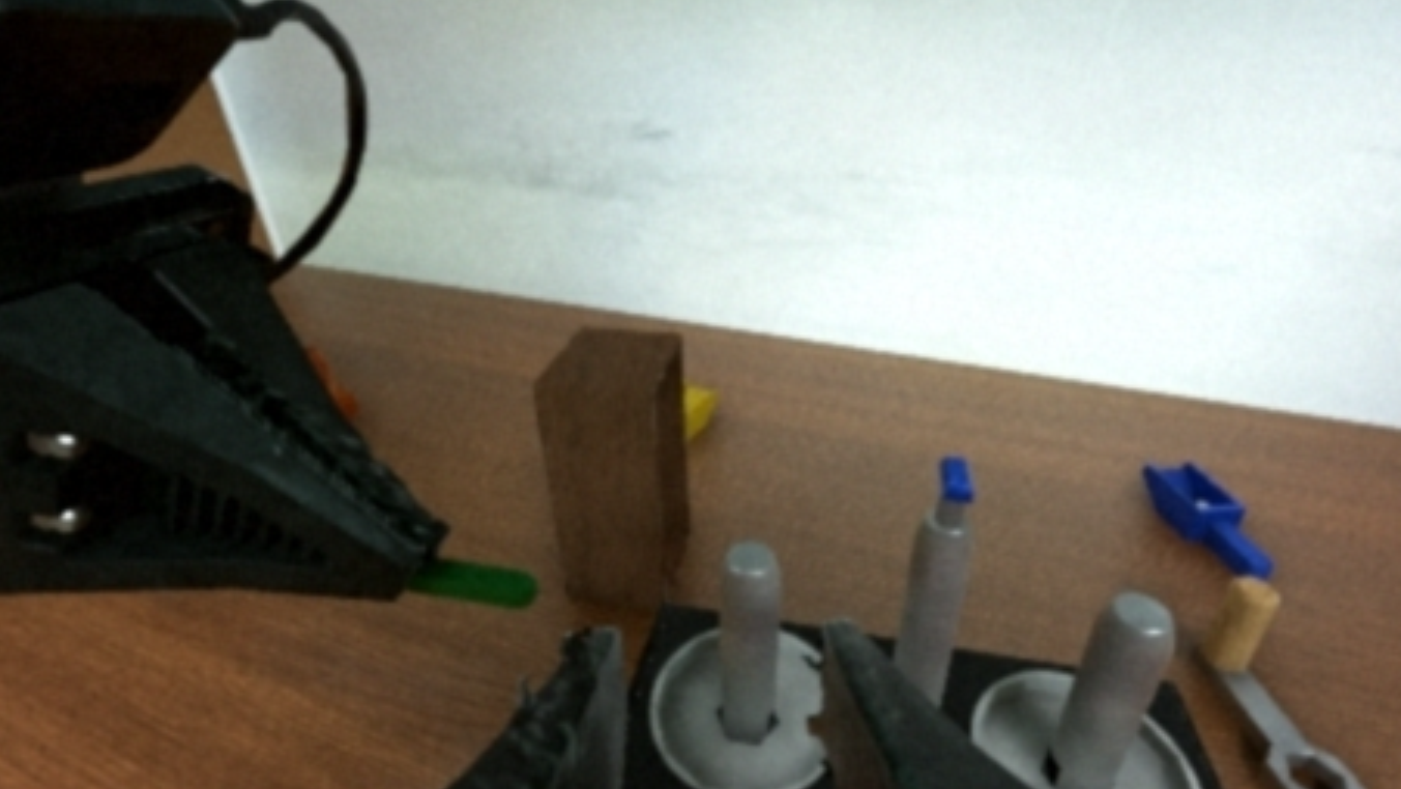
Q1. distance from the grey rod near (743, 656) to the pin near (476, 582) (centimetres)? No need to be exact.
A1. 6 centimetres

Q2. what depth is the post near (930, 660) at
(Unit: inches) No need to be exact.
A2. 5 inches

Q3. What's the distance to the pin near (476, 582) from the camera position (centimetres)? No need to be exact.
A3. 14 centimetres

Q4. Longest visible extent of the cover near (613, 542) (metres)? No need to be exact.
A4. 0.14 metres

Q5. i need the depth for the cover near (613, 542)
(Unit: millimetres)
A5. 306 millimetres

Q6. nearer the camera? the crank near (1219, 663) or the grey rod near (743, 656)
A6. the grey rod

